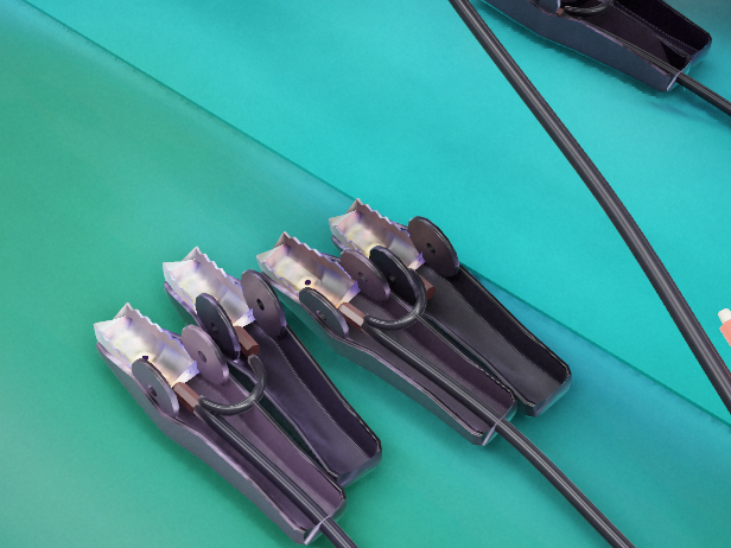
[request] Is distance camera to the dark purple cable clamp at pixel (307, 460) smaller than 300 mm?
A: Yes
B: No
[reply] B
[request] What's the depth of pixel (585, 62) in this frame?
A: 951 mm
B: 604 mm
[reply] B
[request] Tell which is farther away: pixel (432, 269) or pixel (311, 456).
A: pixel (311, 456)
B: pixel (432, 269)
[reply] B
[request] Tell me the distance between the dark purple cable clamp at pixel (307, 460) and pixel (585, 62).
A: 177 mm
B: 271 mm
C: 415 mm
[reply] B
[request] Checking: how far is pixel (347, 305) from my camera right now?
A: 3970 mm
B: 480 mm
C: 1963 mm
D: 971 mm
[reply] B
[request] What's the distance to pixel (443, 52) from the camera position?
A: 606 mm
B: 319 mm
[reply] A
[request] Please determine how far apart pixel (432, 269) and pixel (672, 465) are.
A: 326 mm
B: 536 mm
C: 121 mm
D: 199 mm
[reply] C
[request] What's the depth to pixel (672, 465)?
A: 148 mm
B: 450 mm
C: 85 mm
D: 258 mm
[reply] B
